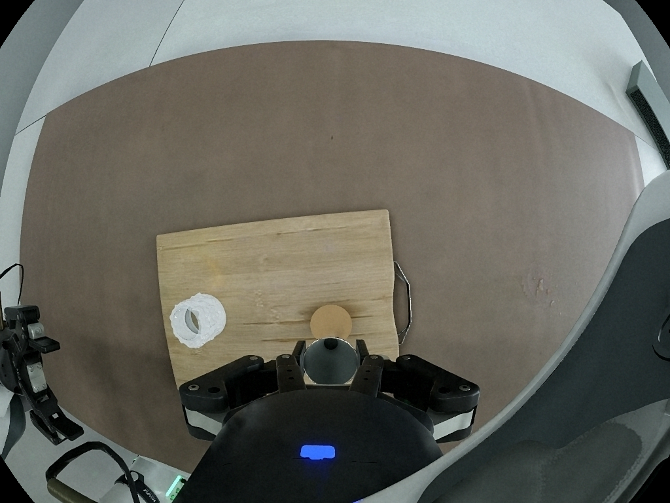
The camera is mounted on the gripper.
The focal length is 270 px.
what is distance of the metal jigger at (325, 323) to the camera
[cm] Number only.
25.1
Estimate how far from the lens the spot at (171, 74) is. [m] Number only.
0.360
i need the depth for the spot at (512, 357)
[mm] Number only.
327
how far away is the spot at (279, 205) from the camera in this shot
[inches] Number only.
13.6
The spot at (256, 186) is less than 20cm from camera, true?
no
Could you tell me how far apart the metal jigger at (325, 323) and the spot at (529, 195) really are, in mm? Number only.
354
